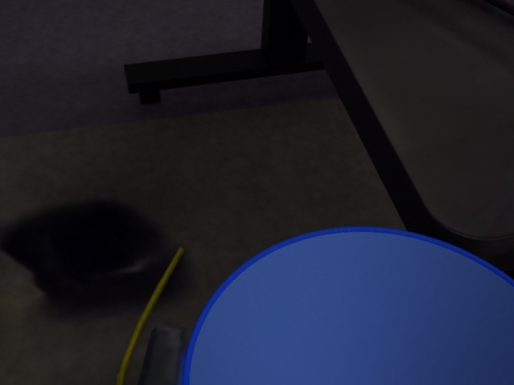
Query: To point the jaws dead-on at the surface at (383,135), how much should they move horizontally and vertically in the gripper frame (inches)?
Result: I'd say 0.9in right and 1.0in up.
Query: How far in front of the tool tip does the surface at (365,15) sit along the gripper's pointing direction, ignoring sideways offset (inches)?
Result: That'd be 7.2in.
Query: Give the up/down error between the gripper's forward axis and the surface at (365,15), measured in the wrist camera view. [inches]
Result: Moving 2.7in up aligns it.
